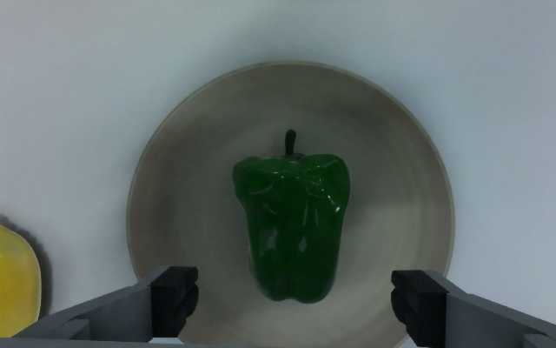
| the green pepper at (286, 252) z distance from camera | 0.12 m |
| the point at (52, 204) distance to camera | 0.18 m |
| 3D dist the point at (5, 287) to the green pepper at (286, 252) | 0.22 m |
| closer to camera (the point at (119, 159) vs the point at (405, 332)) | the point at (405, 332) |
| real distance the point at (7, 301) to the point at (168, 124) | 0.18 m |
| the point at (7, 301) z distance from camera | 0.16 m |
